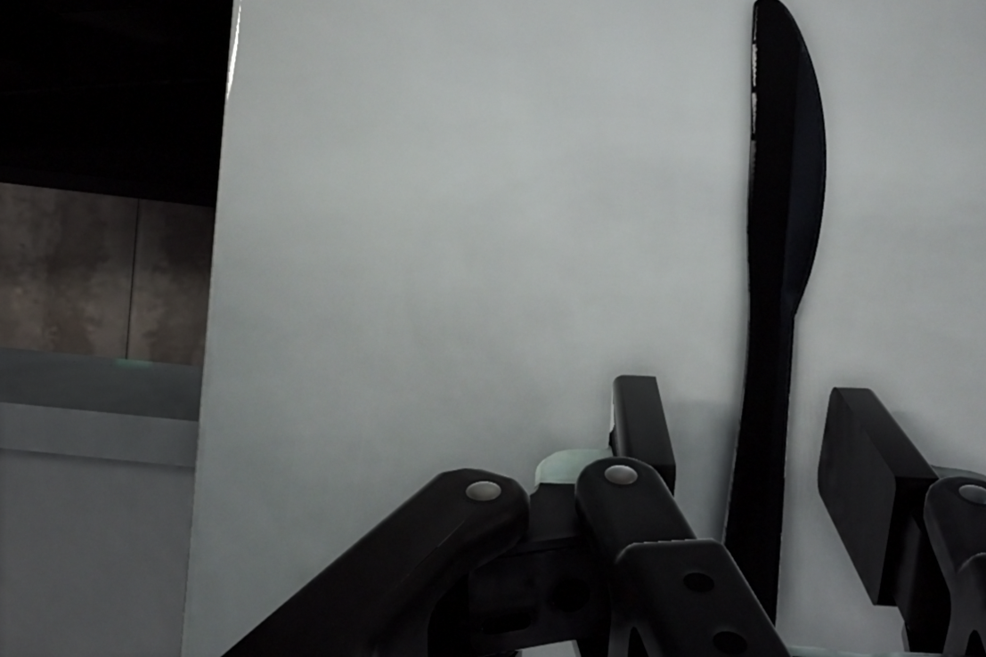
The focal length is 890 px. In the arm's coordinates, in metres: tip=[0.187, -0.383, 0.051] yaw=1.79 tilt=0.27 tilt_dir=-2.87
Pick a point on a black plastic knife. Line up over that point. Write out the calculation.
Black plastic knife: at (795, 113)
Going straight down, the gripper lands at: (722, 412)
Error right in the image ~ 0.011 m
Error up in the image ~ 0.062 m
Image right, in the arm's axes = (cos(yaw), sin(yaw)) = (cos(1.79), sin(1.79)) = (-0.217, 0.976)
Image up, in the arm's axes = (-sin(yaw), cos(yaw)) = (-0.976, -0.217)
Move = error right * image right + error up * image up = 0.011 * (-0.217, 0.976) + 0.062 * (-0.976, -0.217) = (-0.063, -0.003) m
Target = tip + move = (0.187, -0.383) + (-0.063, -0.003) = (0.124, -0.386) m
Distance to move = sqrt((-0.063)**2 + (-0.003)**2) = 0.063 m
Already lined up (within 0.02 m)? 0.063 >= 0.02, so no
